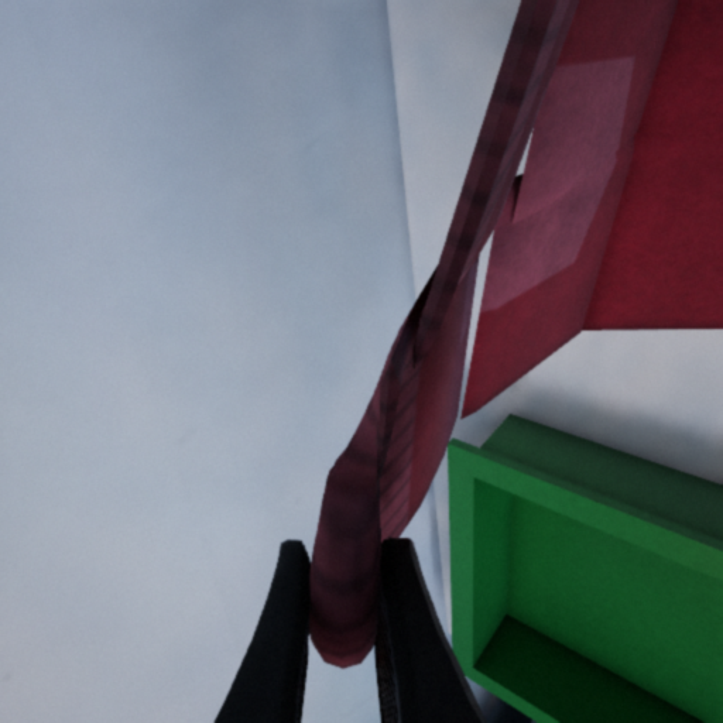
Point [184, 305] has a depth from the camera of 12.4in.
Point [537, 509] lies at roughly 19.7in from the camera.
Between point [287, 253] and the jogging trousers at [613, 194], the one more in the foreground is the jogging trousers at [613, 194].
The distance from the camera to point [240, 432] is 14.4in.
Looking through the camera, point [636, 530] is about 14.1in away.
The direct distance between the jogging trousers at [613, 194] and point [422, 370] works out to 4.9in.
